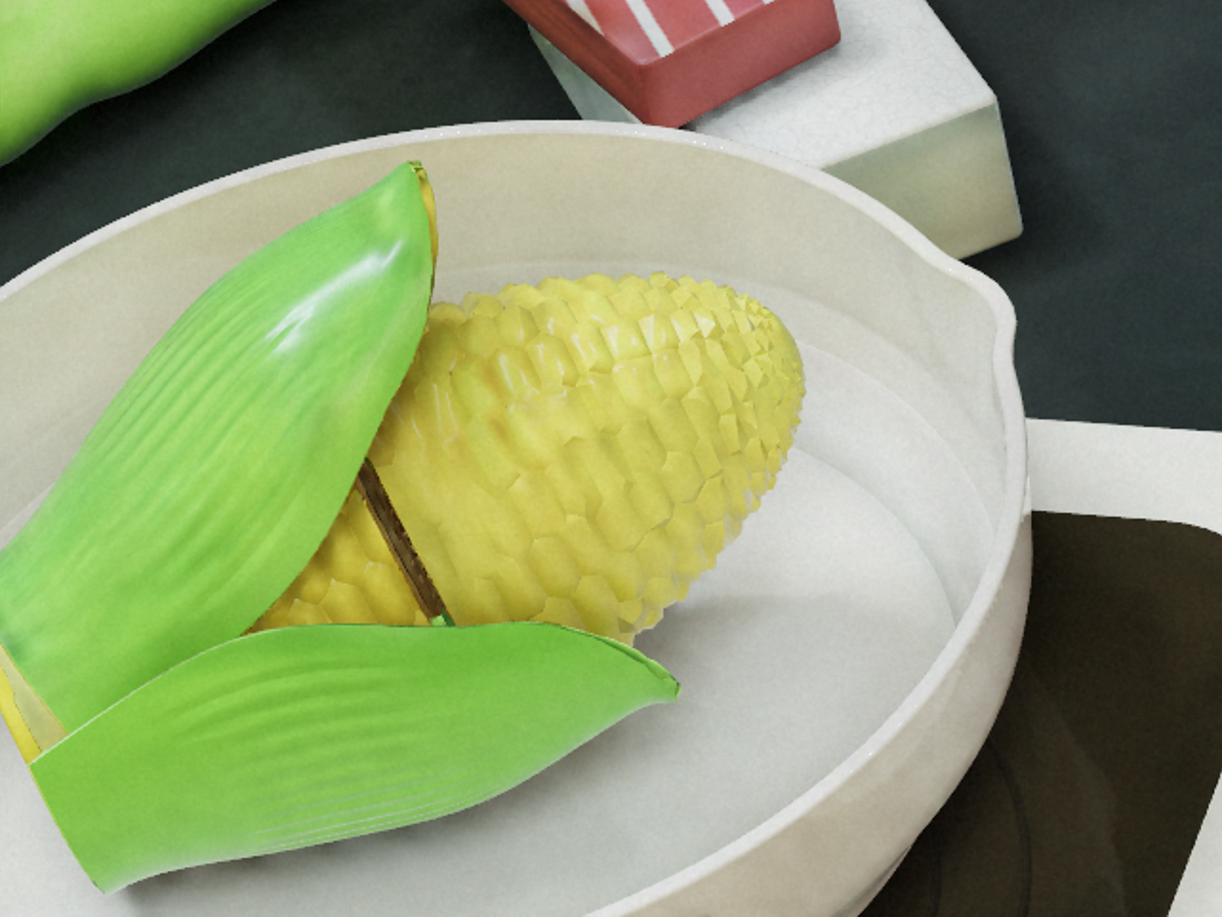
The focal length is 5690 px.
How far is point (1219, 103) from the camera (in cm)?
64.8
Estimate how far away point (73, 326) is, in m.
0.558
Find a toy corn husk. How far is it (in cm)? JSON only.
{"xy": [243, 363], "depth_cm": 50.0}
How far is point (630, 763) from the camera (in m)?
0.527
